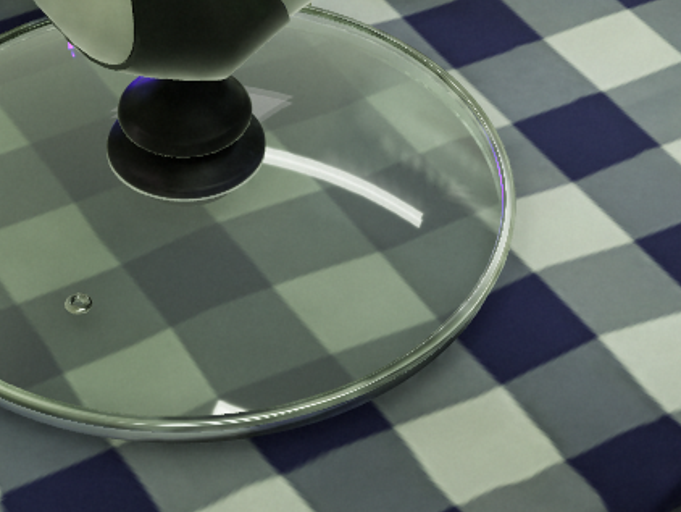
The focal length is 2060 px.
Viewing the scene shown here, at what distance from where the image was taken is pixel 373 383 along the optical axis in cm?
70.8

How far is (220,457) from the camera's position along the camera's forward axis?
2.287 feet

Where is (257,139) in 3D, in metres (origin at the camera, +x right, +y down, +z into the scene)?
(-0.031, -0.043, 0.765)

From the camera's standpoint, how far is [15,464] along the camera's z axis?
693 millimetres

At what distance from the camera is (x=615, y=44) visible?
87.0cm

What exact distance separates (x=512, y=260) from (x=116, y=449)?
0.560 feet

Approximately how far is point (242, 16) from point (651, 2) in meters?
0.34

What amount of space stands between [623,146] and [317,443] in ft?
0.66

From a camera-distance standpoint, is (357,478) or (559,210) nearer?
(357,478)

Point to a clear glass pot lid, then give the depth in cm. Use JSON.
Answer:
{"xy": [112, 281], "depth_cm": 72.3}

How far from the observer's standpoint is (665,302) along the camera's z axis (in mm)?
757

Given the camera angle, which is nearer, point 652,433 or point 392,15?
point 652,433

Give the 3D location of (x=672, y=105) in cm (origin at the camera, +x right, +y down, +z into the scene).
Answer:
(13.4, -6.1, 84.1)

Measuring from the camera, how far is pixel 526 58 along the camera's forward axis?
2.827 feet

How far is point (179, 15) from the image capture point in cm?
58.6

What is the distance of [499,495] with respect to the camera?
68.7 cm

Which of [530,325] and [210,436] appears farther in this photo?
[530,325]

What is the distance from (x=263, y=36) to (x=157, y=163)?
0.15 metres
